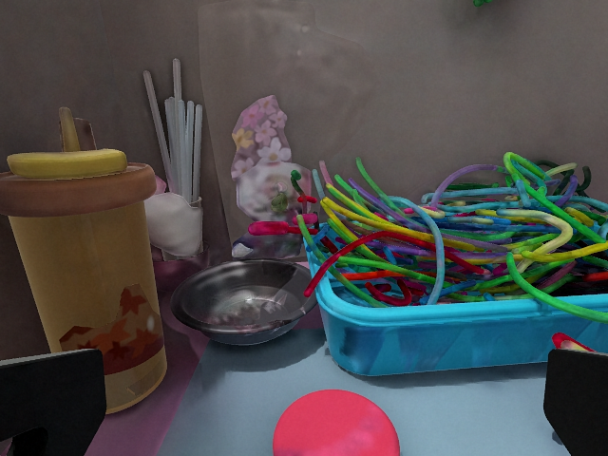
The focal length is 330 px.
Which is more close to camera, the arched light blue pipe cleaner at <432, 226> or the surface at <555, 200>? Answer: the arched light blue pipe cleaner at <432, 226>
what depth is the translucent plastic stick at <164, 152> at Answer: ~39.8 centimeters
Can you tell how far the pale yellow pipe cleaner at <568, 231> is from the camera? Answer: ~27.4 centimeters
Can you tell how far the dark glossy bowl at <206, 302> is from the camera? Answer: ~34.9 centimeters
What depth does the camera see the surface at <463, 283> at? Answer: ~31.6 centimeters
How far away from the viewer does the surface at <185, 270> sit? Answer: ~38.5 centimeters
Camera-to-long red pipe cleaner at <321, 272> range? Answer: ~28.5 centimeters
